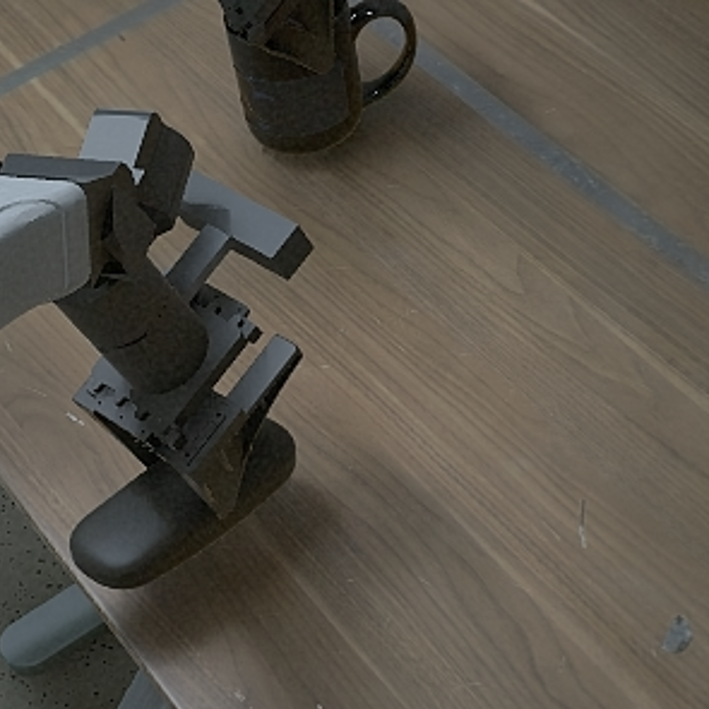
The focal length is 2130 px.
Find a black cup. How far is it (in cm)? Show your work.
Pixel: (267, 85)
Edge pixels: (238, 86), (410, 67)
Apparent span = √((410 − 238)² + (86 − 67)²) = 173 px
True span ≈ 12.9 cm
Depth = focal length × true span ÷ apparent span = 2130 × 12.9 ÷ 173 = 158.8 cm
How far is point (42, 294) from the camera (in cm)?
106.1
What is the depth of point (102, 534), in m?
1.298
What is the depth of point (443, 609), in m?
1.302
